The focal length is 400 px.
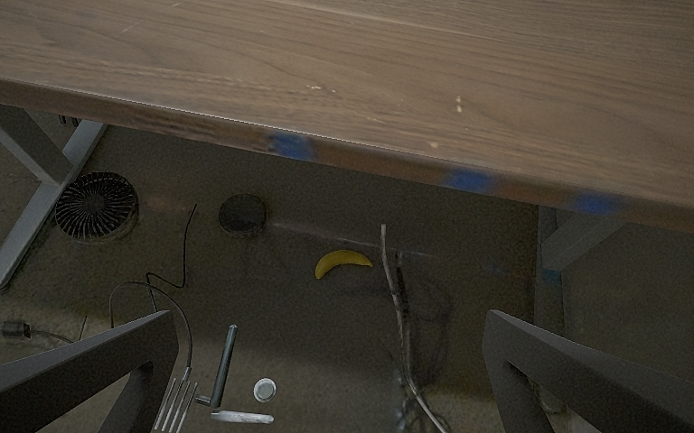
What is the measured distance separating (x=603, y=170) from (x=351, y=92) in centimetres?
14.4

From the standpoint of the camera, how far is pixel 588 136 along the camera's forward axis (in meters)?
0.228

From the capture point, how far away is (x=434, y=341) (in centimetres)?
102.9

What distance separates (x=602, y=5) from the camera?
293 mm

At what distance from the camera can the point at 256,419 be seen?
54.5cm

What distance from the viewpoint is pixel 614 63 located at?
0.261 m

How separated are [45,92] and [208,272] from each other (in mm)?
910

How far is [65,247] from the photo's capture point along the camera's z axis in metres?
1.095

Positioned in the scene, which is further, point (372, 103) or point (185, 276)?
point (185, 276)

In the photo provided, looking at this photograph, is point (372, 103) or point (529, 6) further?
point (529, 6)

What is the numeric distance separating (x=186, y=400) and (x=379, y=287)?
0.541m

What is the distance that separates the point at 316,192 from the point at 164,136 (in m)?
0.539

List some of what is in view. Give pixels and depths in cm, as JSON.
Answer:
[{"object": "floor fan", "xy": [110, 212], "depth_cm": 106.1}, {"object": "banana", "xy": [332, 260], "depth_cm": 108.7}]

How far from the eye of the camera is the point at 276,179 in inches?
49.15

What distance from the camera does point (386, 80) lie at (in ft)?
0.788

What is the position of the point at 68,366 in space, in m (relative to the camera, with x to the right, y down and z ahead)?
(-0.051, 0.027, 0.073)

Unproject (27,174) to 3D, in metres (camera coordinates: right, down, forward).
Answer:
(-0.960, -0.126, 1.203)

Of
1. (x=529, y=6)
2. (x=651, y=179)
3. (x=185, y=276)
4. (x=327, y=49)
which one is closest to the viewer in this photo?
(x=651, y=179)
